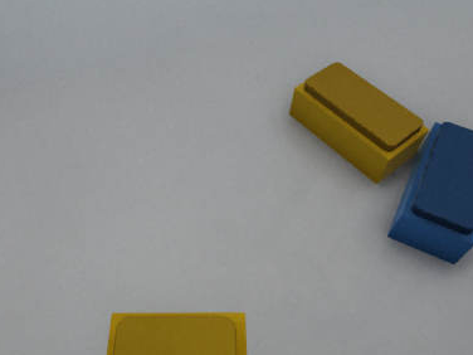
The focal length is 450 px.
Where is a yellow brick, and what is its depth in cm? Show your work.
Location: (379, 123)
Opposite edges: (307, 78), (408, 159)
Span in pixels = √((408 - 307)² + (159 - 78)²) = 129 px
True span ≈ 6.7 cm
Distance from the camera = focal length · true span / span in pixels = 450 · 6.7 / 129 = 23.4 cm
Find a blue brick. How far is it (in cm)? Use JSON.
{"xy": [456, 173], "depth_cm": 20.3}
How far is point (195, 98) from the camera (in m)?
0.258
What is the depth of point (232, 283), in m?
0.197
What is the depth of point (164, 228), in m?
0.212
